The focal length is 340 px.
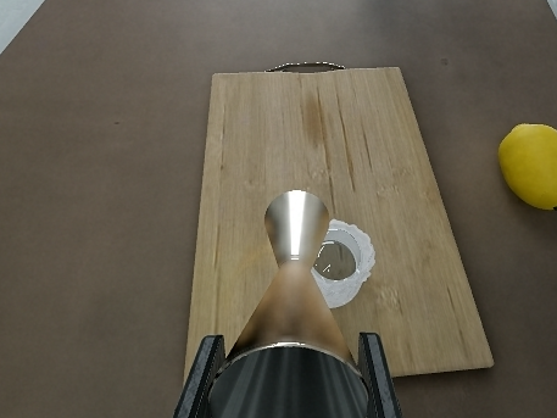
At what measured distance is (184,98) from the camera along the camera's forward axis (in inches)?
16.07

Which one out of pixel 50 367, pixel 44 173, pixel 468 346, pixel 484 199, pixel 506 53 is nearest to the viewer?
pixel 468 346

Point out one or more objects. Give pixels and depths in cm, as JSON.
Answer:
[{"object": "yellow lemon", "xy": [546, 184], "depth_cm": 28.5}, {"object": "metal jigger", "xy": [291, 386], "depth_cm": 13.1}]

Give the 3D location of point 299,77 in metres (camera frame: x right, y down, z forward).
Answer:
(0.028, -0.168, 0.395)

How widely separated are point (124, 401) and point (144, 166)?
20.8 cm

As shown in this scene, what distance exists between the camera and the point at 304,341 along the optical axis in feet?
0.314

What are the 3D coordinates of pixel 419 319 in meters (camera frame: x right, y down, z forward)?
(0.119, 0.087, 0.286)

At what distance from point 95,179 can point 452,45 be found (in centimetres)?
48.6

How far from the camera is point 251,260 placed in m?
0.313

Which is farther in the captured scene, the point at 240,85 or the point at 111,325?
the point at 240,85

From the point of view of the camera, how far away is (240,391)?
0.122 metres

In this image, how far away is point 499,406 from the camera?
0.274 meters

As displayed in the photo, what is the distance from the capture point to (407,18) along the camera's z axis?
1.481ft

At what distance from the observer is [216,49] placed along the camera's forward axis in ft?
1.443

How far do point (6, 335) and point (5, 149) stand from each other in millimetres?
199

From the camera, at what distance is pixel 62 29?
1.530 feet

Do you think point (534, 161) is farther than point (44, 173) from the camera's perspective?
No

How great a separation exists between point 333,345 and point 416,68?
42.3cm
